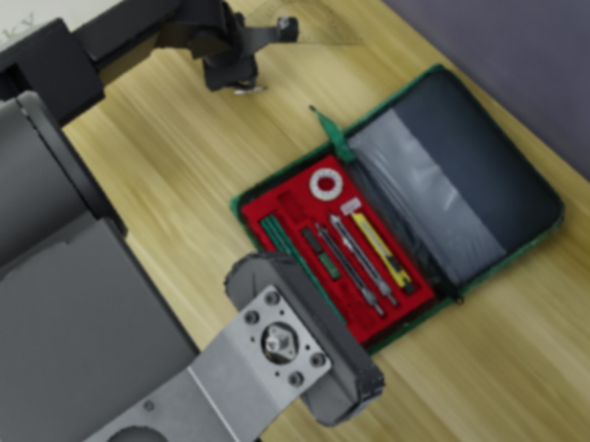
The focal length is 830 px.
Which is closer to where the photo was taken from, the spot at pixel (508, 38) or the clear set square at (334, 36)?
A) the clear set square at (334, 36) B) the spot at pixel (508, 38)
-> B
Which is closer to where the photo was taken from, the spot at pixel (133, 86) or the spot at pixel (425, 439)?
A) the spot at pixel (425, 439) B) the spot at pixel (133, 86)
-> A
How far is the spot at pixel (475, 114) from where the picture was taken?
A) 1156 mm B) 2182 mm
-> A
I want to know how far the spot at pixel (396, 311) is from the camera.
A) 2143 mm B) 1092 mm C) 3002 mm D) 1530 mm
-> B
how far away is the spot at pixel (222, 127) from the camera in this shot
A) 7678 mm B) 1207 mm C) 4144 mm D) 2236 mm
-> B
